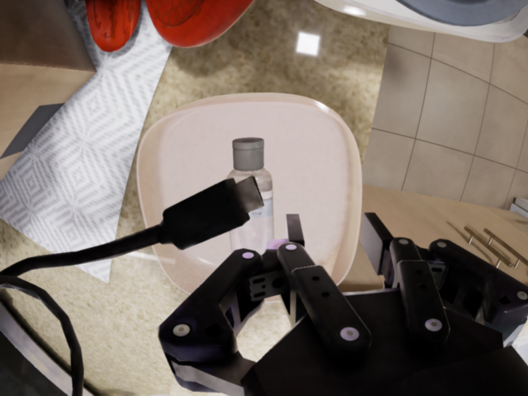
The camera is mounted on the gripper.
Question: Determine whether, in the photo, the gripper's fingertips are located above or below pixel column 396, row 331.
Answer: Above.

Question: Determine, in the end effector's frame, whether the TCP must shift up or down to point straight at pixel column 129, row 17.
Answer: Up.

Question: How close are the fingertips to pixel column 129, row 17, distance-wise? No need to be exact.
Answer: Approx. 21 centimeters.

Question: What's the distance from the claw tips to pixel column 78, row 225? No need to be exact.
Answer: Approx. 24 centimeters.

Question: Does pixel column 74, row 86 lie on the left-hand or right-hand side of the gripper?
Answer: Left.

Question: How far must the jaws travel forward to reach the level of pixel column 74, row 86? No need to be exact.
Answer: Approx. 4 centimeters.

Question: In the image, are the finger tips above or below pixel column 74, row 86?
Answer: Below.

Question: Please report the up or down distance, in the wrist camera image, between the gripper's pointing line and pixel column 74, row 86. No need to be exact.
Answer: 10 centimeters up.

